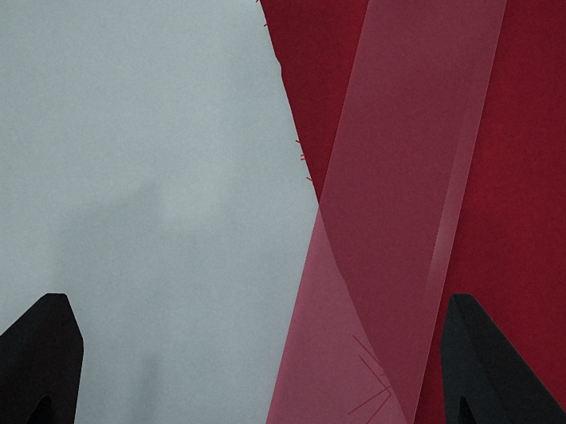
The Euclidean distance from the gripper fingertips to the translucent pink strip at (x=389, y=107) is 8.3 cm.
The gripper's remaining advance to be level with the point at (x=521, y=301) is 4.1 cm.
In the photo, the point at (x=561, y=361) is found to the right of the gripper.
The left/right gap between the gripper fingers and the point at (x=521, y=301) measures 6.1 cm to the right.
